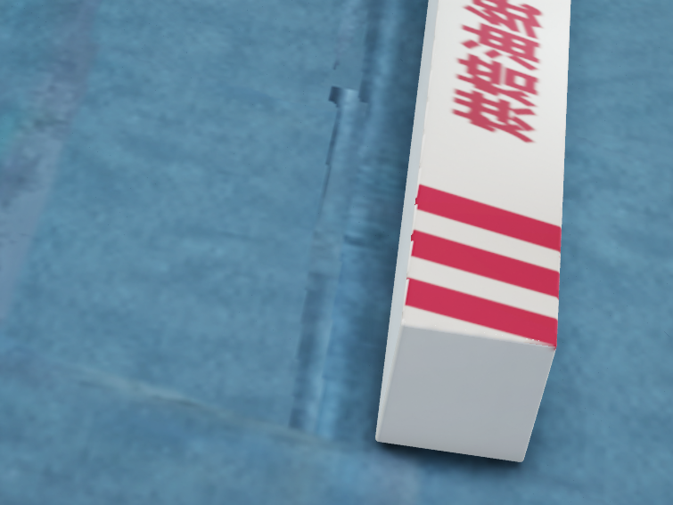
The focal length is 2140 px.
Checking: how far is the surface at (240,361) from the surface at (16,432)? Answer in centimetres.
Answer:
about 7 cm
Estimate, in the real 3D scene, the distance from the surface at (26,441) to the surface at (312,232). Answer in centimetres.
Answer:
about 12 cm
Kindly provide the distance between the surface at (179,346) and the surface at (12,413). Answer in centimetres.
Answer:
about 5 cm
Report the depth value at the surface at (240,361). Answer in centimetres.
Answer:
about 59 cm
